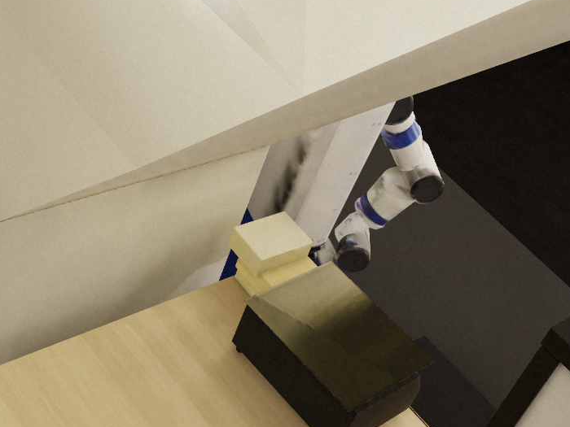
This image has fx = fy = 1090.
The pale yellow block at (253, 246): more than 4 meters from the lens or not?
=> Nope.
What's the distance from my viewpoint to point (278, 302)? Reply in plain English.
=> Point (278, 302) lies at roughly 2.32 meters from the camera.
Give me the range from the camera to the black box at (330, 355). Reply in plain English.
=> The scene depth at the black box at (330, 355) is 2.25 meters.
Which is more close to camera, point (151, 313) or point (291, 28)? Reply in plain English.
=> Of the two, point (151, 313) and point (291, 28), the one nearest the camera is point (291, 28).
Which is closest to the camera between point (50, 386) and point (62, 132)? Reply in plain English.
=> Between point (50, 386) and point (62, 132), the lens is nearest to point (62, 132).
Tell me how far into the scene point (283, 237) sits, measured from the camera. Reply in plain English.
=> Point (283, 237) is at a depth of 2.53 meters.
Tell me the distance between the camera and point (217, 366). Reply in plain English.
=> The photo places point (217, 366) at a depth of 2.38 meters.
